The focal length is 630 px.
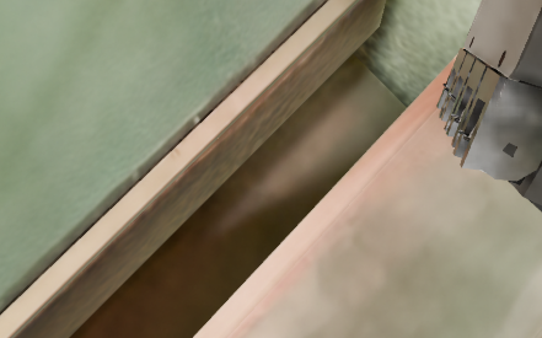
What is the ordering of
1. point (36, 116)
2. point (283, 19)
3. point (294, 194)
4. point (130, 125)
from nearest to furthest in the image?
1. point (36, 116)
2. point (130, 125)
3. point (283, 19)
4. point (294, 194)

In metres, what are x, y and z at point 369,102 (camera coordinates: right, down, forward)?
(0.145, -0.098, 0.936)

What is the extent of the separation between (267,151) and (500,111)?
2.370 ft

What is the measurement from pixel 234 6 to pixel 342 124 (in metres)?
0.399

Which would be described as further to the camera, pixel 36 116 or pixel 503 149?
pixel 36 116

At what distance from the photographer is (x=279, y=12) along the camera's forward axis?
61.2 centimetres

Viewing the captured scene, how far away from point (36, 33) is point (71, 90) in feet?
0.198

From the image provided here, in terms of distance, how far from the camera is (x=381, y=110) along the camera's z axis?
36.94 inches

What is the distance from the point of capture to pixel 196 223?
2.830 feet

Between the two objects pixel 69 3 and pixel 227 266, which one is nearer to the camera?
pixel 69 3

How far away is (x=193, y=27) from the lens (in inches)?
20.99

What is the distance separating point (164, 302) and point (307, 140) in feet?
0.990

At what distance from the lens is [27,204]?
0.506 m

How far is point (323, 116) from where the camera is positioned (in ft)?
3.017

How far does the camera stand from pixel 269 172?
89.2 cm

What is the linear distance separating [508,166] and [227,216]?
70.7 centimetres

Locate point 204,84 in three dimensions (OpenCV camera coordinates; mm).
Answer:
(-62, -79, 588)

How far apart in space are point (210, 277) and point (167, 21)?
1.438ft

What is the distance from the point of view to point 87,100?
49.1 centimetres

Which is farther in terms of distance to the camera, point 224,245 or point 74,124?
point 224,245

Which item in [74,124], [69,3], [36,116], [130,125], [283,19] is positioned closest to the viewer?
[69,3]

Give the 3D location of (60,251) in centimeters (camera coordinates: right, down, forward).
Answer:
(-19.1, 7.5, 57.1)

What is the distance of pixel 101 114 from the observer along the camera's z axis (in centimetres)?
51.1
